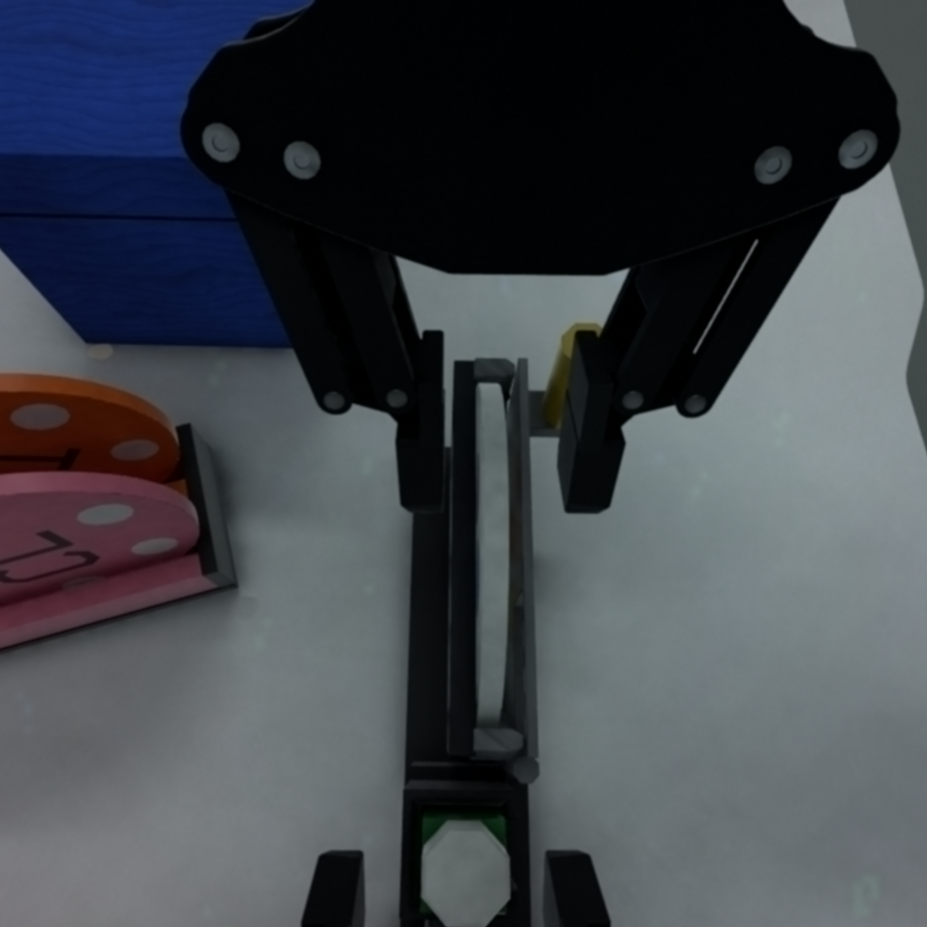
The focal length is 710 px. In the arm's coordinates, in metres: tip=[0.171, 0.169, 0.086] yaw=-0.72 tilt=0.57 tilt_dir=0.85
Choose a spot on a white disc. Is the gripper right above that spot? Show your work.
White disc: at (495, 551)
Going straight down, the gripper lands at: (452, 868)
Offset right in the picture ~ 0.010 m
Offset up in the picture ~ 0.067 m
Picture right, in the arm's axes = (cos(yaw), sin(yaw)) = (cos(-0.72), sin(-0.72)) = (0.752, -0.659)
Picture up, in the arm's axes = (-sin(yaw), cos(yaw)) = (0.659, 0.752)
Move = offset right * picture right + offset up * picture up = 0.010 * (0.752, -0.659) + 0.067 * (0.659, 0.752) = (0.052, 0.044) m
New position = tip + move = (0.171, 0.169) + (0.052, 0.044) = (0.223, 0.213) m
Distance to move = sqrt(0.052**2 + 0.044**2) = 0.068 m
Lined up (within 0.02 m)? 0.068 >= 0.02, so no
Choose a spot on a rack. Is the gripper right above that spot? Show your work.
Rack: at (186, 584)
Going straight down, the gripper lands at: (452, 868)
Offset right in the picture ~ -0.095 m
Offset up in the picture ~ 0.079 m
Picture right, in the arm's axes = (cos(yaw), sin(yaw)) = (cos(-0.72), sin(-0.72)) = (0.752, -0.659)
Picture up, in the arm's axes = (-sin(yaw), cos(yaw)) = (0.659, 0.752)
Move = offset right * picture right + offset up * picture up = -0.095 * (0.752, -0.659) + 0.079 * (0.659, 0.752) = (-0.019, 0.122) m
New position = tip + move = (0.171, 0.169) + (-0.019, 0.122) = (0.152, 0.291) m
Distance to move = sqrt((-0.019)**2 + 0.122**2) = 0.123 m
Lined up (within 0.02 m)? 0.123 >= 0.02, so no
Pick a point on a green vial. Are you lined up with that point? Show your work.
Green vial: at (470, 868)
Going straight down, the gripper lands at: (452, 868)
Offset right in the picture ~ 0.004 m
Offset up in the picture ~ 0.000 m
Picture right, in the arm's axes = (cos(yaw), sin(yaw)) = (cos(-0.72), sin(-0.72)) = (0.752, -0.659)
Picture up, in the arm's axes = (-sin(yaw), cos(yaw)) = (0.659, 0.752)
Move = offset right * picture right + offset up * picture up = 0.004 * (0.752, -0.659) + 0.000 * (0.659, 0.752) = (0.003, -0.003) m
New position = tip + move = (0.171, 0.169) + (0.003, -0.003) = (0.174, 0.166) m
Distance to move = sqrt(0.003**2 + (-0.003)**2) = 0.004 m
Lined up (within 0.02 m)? 0.004 < 0.02, so yes
